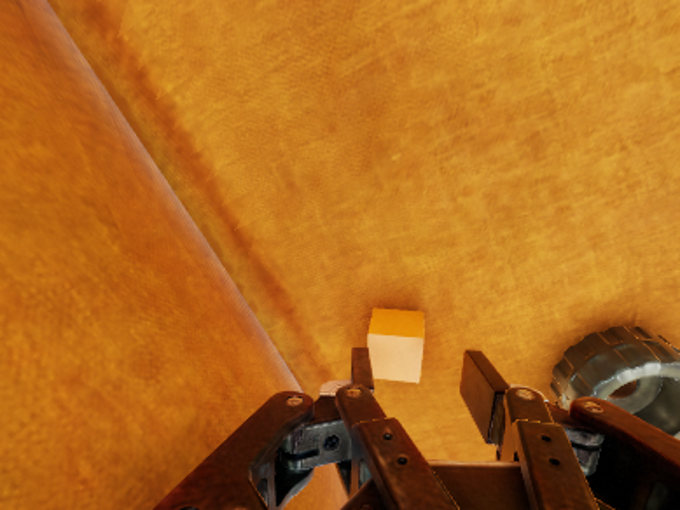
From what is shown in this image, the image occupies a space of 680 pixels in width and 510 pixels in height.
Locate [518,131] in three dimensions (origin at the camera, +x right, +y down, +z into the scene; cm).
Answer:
(7.3, -4.7, 16.6)

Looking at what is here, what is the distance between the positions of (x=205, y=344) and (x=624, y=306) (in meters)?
0.190

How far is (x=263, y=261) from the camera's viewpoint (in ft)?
0.660

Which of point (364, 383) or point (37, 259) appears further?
point (364, 383)

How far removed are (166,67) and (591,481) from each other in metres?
0.219

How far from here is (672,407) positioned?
173 millimetres

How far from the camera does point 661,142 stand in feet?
0.531

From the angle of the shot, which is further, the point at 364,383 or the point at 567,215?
the point at 567,215

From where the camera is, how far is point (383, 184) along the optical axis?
0.178 m

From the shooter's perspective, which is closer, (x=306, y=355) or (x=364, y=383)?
(x=364, y=383)

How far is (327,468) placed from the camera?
17.5 cm

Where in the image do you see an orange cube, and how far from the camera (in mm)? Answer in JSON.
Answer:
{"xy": [392, 329], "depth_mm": 177}

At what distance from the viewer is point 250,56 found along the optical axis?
0.170 meters

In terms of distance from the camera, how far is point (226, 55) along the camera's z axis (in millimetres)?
172

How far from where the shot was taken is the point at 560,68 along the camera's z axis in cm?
15.8

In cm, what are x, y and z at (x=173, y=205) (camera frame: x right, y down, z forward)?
(-6.4, -1.7, 15.9)

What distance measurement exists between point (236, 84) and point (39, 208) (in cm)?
9.6

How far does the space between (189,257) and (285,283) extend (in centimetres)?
6.1
